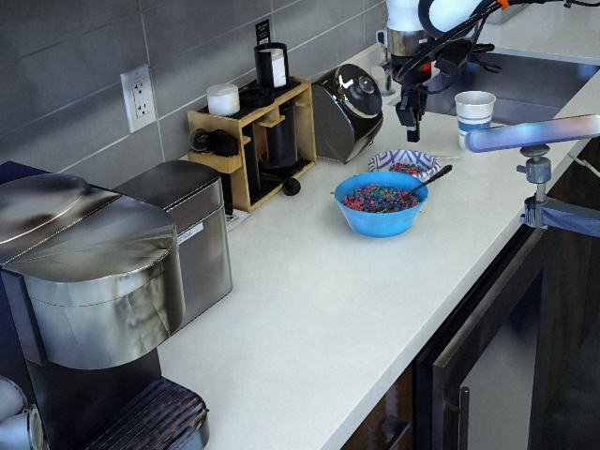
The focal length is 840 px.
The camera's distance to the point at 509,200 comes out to 1.65 meters.
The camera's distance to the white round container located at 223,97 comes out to 1.60 meters.
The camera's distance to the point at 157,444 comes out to 1.06 meters.
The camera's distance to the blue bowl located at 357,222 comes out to 1.54 meters.
